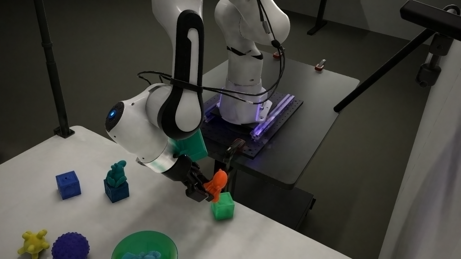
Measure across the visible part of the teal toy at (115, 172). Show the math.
Physical size ≈ 7.5 cm
Edges: (115, 162), (116, 187)
Apparent size = √((116 - 115)² + (187 - 162)²) = 25 px
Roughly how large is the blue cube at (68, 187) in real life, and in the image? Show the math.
Physical size ≈ 7.4 cm
Edges: (64, 173), (72, 196)
Apparent size = √((72 - 64)² + (196 - 173)²) = 24 px
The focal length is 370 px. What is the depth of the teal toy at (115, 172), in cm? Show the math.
Depth = focal length · physical size / apparent size = 370 · 7.5 / 25 = 111.0 cm
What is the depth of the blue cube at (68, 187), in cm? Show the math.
Depth = focal length · physical size / apparent size = 370 · 7.4 / 24 = 114.1 cm
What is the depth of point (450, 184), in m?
0.901
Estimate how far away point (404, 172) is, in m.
2.551
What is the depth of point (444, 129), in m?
1.423
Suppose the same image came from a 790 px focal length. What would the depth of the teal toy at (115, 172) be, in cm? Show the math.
Depth = focal length · physical size / apparent size = 790 · 7.5 / 25 = 237.0 cm
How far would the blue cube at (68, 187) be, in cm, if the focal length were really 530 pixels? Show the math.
Depth = focal length · physical size / apparent size = 530 · 7.4 / 24 = 163.4 cm
